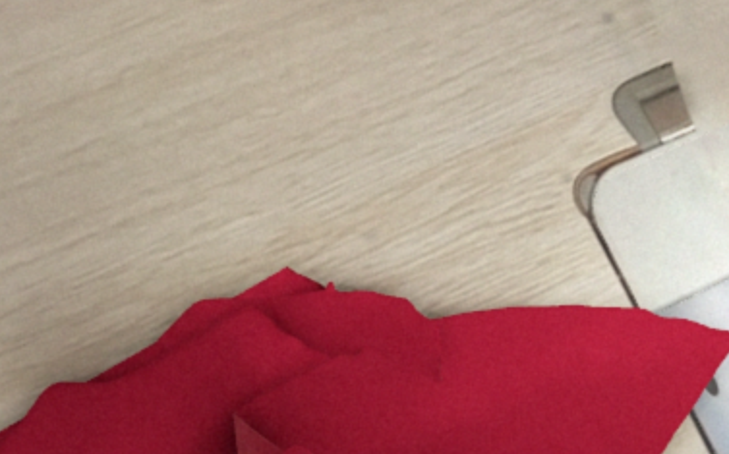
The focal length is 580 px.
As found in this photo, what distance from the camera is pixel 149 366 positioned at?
217 millimetres

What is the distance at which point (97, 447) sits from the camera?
0.21 meters

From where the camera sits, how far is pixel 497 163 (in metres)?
0.24

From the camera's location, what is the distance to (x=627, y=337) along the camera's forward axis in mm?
229

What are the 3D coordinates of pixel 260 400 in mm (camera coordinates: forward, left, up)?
(210, 37, -61)

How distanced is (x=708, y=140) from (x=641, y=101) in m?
0.03

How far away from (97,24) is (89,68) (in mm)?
21

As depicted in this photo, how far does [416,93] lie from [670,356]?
0.15m

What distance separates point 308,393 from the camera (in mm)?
212

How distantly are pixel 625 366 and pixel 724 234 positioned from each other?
7.1cm

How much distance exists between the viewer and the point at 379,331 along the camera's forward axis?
0.718ft

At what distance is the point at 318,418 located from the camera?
0.687 feet

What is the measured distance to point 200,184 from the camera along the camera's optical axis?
238 mm

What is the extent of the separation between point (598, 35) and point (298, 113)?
13.7 cm

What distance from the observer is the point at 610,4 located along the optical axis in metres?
0.26

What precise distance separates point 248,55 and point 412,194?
0.306 feet

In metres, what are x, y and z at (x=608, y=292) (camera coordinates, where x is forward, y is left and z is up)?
(0.235, -0.099, -0.026)

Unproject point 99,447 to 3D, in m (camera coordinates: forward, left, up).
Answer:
(0.211, 0.094, -0.078)
